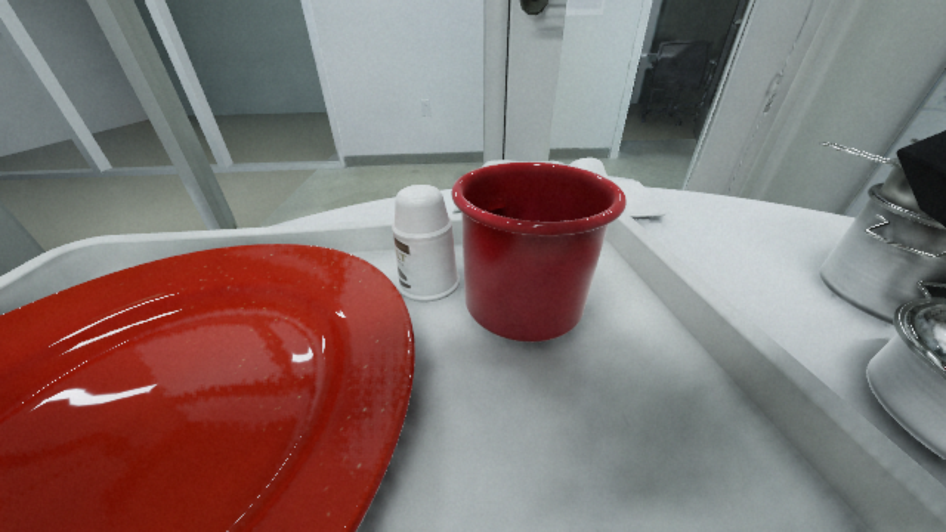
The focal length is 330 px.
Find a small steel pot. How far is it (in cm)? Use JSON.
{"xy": [906, 393], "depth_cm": 15.0}
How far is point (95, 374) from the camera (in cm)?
17.7
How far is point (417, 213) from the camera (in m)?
0.194
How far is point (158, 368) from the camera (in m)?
0.177
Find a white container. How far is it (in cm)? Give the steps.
Pixel: (427, 256)
Endpoints: (418, 184), (430, 301)
Size in the image = sqrt((430 - 418)^2 + (301 - 184)^2) = 118 px
Real size: about 7.7 cm
Distance = focal length * real size / size in the image = 330 * 7.7 / 118 = 21.5 cm
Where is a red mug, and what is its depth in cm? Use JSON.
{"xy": [506, 219], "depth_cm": 14.4}
